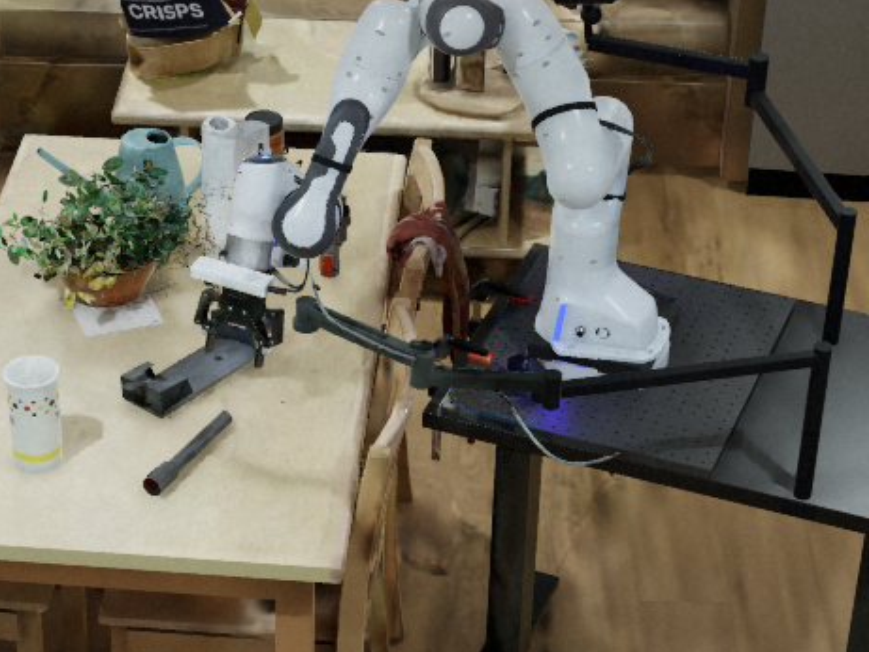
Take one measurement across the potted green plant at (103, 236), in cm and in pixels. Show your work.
Actual span ~ 24.9 cm
Edge pixels: (56, 179), (144, 286)
Apparent span = sqrt((144 - 56)**2 + (286 - 179)**2) = 139 px
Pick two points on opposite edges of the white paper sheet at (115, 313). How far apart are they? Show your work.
Actual span ~ 14.4 cm
Edge pixels: (77, 321), (156, 306)
Apparent span = sqrt((156 - 77)**2 + (321 - 306)**2) = 80 px
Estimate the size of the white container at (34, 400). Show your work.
Actual span ~ 19.2 cm
Edge pixels: (31, 356), (34, 474)
Apparent span = sqrt((34 - 31)**2 + (474 - 356)**2) = 118 px
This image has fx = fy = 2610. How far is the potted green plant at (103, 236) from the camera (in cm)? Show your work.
Depth = focal length * actual span / apparent span = 2610 * 24.9 / 139 = 467.5 cm
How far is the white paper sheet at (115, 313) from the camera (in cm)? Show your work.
Depth = focal length * actual span / apparent span = 2610 * 14.4 / 80 = 469.8 cm
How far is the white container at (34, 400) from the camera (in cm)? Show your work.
Depth = focal length * actual span / apparent span = 2610 * 19.2 / 118 = 424.7 cm
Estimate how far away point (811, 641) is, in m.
5.005
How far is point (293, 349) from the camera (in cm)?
451.6
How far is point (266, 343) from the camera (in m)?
4.255
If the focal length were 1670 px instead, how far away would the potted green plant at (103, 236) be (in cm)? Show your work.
Depth = focal length * actual span / apparent span = 1670 * 24.9 / 139 = 299.2 cm
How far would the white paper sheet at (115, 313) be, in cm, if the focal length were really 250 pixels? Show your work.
Depth = focal length * actual span / apparent span = 250 * 14.4 / 80 = 45.0 cm
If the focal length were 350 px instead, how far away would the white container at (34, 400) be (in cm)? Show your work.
Depth = focal length * actual span / apparent span = 350 * 19.2 / 118 = 56.9 cm
